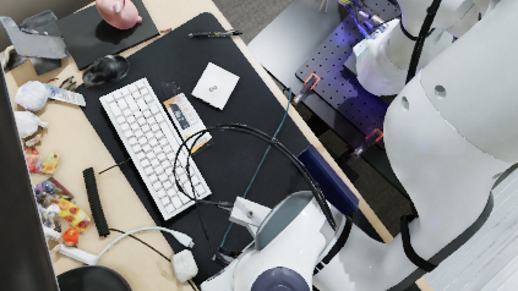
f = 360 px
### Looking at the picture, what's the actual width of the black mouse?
67mm

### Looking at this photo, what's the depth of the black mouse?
854mm

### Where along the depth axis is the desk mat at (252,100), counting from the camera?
901mm

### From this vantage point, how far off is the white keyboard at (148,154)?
810mm

